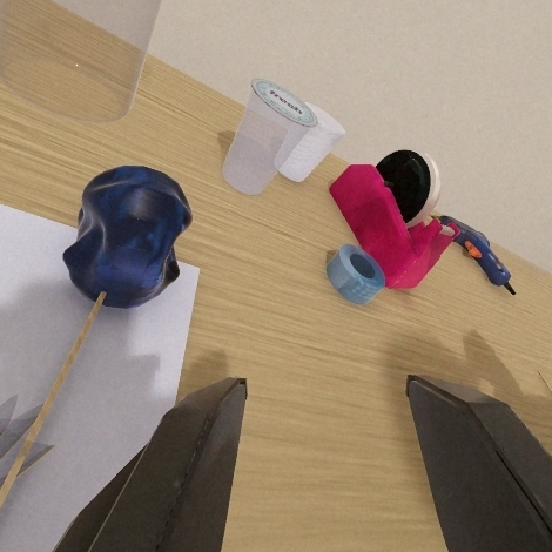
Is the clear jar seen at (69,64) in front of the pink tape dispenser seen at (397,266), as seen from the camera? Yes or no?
Yes.
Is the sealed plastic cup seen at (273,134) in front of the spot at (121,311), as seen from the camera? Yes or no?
No.
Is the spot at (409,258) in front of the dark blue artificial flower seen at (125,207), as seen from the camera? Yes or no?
No.
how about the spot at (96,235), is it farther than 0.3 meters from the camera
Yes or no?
No.
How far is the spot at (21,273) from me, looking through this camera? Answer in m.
Depth: 0.214 meters.
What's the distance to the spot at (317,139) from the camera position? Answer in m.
Approximately 0.395 meters.
